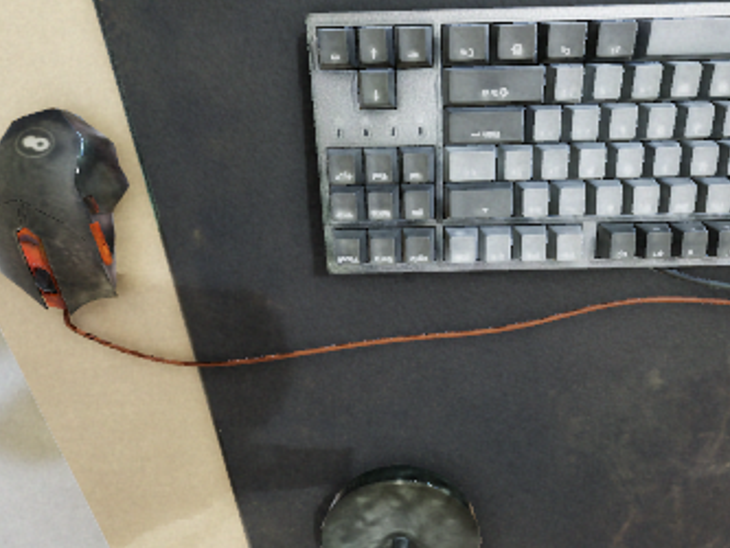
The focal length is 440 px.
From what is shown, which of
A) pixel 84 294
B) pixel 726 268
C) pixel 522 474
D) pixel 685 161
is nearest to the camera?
pixel 685 161

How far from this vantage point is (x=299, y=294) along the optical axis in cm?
29.3

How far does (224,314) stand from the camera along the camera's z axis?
30.5cm

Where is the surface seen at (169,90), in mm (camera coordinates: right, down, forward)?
(-106, -102, 264)

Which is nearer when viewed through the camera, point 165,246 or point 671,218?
point 671,218

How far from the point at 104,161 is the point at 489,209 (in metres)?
0.218

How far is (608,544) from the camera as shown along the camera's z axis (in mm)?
326

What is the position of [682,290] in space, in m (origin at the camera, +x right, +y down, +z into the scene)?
(0.204, 0.011, 0.253)

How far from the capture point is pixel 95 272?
0.284 metres

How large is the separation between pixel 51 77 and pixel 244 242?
13.5 cm

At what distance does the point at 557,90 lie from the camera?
206 mm

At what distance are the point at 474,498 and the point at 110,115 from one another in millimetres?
357

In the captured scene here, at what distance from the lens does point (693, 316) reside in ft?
0.844

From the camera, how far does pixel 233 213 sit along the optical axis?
0.281m

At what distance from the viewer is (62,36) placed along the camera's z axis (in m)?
0.267

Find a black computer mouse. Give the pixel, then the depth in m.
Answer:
(25,209), 0.261 m

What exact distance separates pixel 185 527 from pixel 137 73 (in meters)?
0.340

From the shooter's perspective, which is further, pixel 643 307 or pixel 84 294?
pixel 84 294
